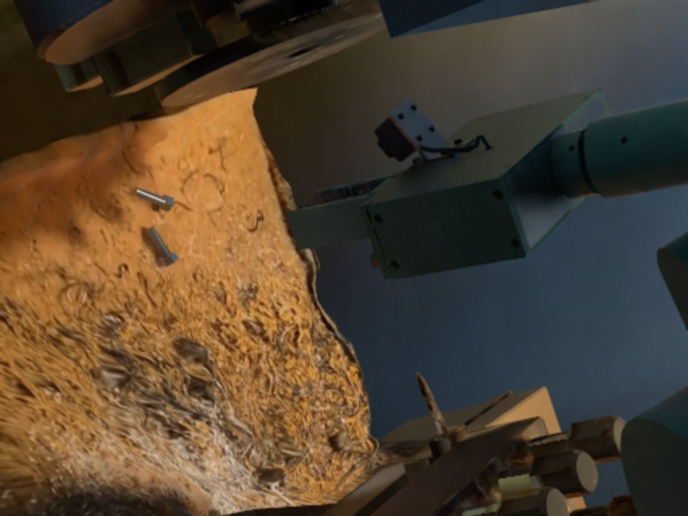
The distance between the lens and pixel column 395, row 488 is 29.5 inches.
Pixel column 383, row 249 lies at roughly 30.5 inches from the camera.
The distance between the lens and the metal bolt at pixel column 161, row 247 is 37.1 inches.
